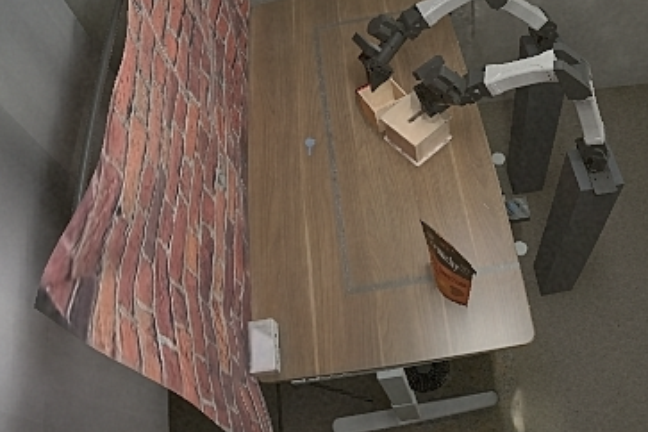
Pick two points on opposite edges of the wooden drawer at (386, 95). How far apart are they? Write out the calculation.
Physical size ≈ 13.4 cm
Edges: (365, 113), (399, 86)
Apparent size = √((399 − 365)² + (113 − 86)²) = 43 px
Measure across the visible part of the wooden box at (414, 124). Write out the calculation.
Physical size ≈ 18.2 cm
Edges: (397, 103), (437, 151)
Apparent size = √((437 − 397)² + (151 − 103)²) = 62 px
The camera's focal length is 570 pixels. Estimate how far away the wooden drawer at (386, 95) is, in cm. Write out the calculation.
Depth = focal length × physical size / apparent size = 570 × 13.4 / 43 = 177.6 cm
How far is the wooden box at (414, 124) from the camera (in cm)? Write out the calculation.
Depth = focal length × physical size / apparent size = 570 × 18.2 / 62 = 167.3 cm
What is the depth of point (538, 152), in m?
2.222
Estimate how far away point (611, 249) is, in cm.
234.2
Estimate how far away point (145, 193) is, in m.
0.948
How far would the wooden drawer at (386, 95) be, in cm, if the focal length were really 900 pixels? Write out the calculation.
Depth = focal length × physical size / apparent size = 900 × 13.4 / 43 = 280.5 cm
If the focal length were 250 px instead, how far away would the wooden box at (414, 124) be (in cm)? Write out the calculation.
Depth = focal length × physical size / apparent size = 250 × 18.2 / 62 = 73.4 cm
